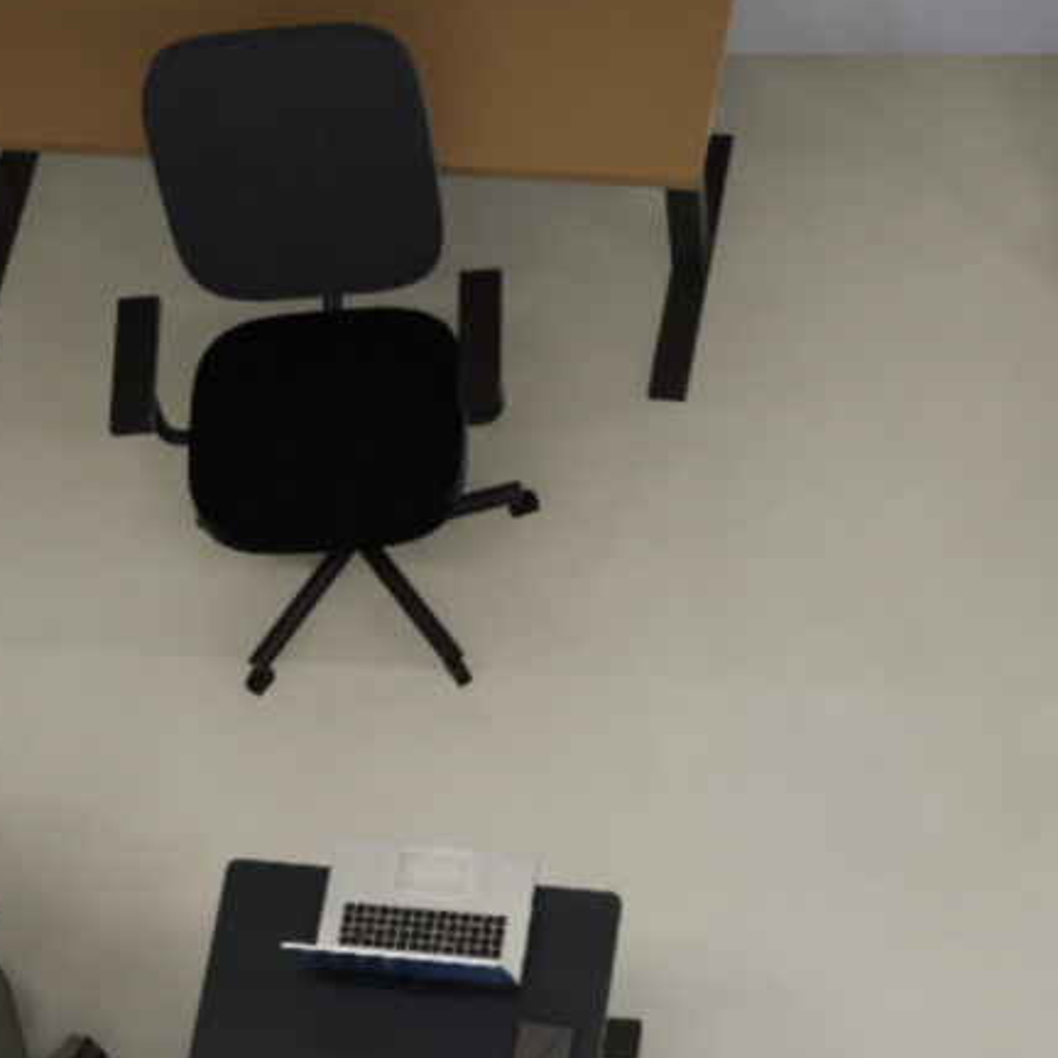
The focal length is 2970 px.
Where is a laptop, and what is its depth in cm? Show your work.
Position in the image: (456, 926)
Opposite edges: (323, 902), (528, 921)
Span in the image = √((528 - 323)² + (921 - 902)²) = 206 px
Actual span ≈ 30.9 cm
Distance = focal length · actual span / span in the image = 2970 · 30.9 / 206 = 445.5 cm
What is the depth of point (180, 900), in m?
5.319
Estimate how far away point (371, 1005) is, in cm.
437.0
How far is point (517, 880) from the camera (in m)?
4.389
